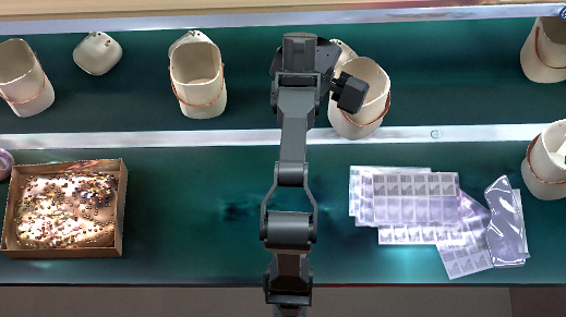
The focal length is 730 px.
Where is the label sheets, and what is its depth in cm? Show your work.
Pixel: (412, 200)
Endpoints: (373, 197), (456, 197)
Apparent size = 456 − 373 = 83 px
True size ≈ 16.5 cm
Depth = focal length × true size / apparent size = 730 × 16.5 / 83 = 145.1 cm
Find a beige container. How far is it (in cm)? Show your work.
Pixel: (194, 92)
Endpoints: (192, 41), (201, 118)
Apparent size = √((201 − 192)² + (118 − 41)²) = 78 px
True size ≈ 16.9 cm
Depth = focal length × true size / apparent size = 730 × 16.9 / 78 = 158.2 cm
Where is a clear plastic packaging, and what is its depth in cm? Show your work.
Pixel: (500, 233)
Endpoints: (497, 178), (510, 268)
Apparent size = √((510 − 497)² + (268 − 178)²) = 91 px
True size ≈ 18.8 cm
Depth = focal length × true size / apparent size = 730 × 18.8 / 91 = 150.8 cm
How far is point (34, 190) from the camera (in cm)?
152.5
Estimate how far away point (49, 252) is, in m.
1.47
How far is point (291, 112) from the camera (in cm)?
116.9
